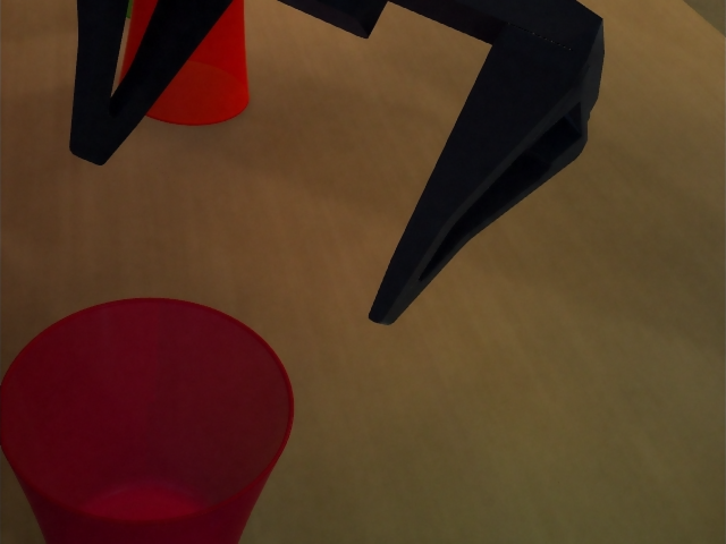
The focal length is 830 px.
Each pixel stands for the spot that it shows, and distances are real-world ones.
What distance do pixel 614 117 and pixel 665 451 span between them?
0.966 feet

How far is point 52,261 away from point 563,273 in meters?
0.252

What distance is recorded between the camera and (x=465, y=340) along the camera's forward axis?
383 millimetres

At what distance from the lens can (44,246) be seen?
0.377 metres

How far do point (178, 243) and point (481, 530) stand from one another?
7.58 inches

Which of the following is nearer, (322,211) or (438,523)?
(438,523)

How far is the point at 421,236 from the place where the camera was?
200 millimetres

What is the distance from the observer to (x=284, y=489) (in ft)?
1.002

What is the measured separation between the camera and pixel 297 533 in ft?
0.962

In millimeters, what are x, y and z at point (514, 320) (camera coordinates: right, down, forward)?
(73, 23, 400)

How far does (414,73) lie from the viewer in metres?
0.572

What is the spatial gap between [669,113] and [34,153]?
1.412 ft

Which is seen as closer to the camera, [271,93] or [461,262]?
[461,262]

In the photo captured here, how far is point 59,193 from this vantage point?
406mm

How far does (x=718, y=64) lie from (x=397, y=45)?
28.4 cm

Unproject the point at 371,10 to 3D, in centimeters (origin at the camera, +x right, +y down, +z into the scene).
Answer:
(0.3, -7.9, 25.2)

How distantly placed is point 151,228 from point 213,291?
0.052m

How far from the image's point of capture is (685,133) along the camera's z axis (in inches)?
22.91

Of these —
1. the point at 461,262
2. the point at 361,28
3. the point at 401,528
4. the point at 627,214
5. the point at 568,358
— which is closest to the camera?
the point at 361,28

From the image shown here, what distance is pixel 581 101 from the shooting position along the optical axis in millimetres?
195

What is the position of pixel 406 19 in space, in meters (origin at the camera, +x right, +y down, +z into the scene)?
(0.033, -0.193, 0.636)

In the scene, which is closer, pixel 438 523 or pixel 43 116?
pixel 438 523

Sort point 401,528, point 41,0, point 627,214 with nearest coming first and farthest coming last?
point 401,528
point 627,214
point 41,0
